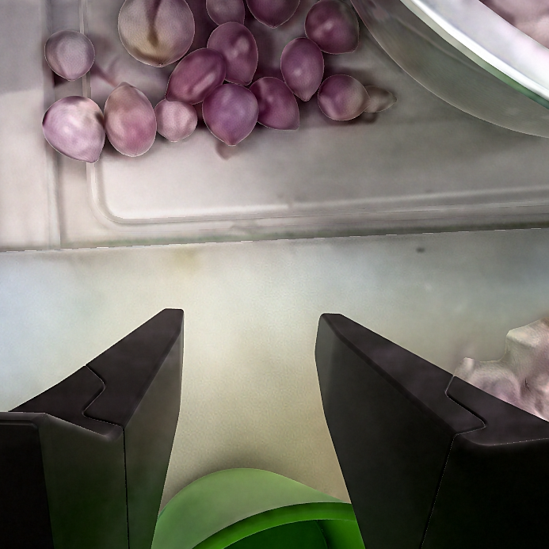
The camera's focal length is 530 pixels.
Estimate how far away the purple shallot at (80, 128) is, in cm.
22.0
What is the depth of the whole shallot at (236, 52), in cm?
23.6
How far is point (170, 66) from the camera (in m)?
0.261
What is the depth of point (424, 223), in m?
0.268
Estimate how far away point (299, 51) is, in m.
0.251
